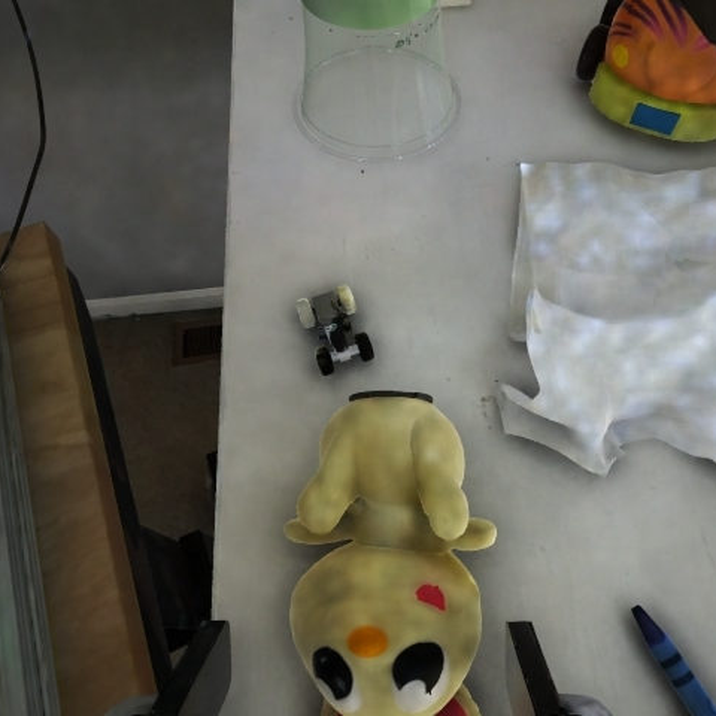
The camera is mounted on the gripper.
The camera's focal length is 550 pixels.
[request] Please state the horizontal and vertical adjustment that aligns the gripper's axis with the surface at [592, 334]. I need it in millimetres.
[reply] 83 right / 87 up
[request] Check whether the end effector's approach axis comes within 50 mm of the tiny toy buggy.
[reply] no
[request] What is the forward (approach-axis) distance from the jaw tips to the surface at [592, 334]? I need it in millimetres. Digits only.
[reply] 50
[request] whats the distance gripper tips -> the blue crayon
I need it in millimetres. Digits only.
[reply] 94
